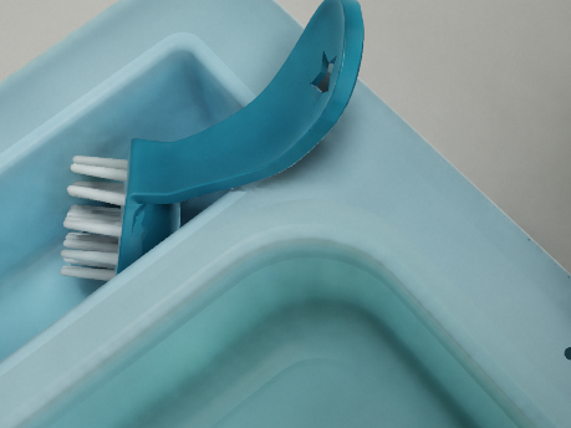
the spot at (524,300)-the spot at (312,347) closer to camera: the spot at (524,300)
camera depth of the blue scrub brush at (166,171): 16.9 centimetres
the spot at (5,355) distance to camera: 19.0 centimetres
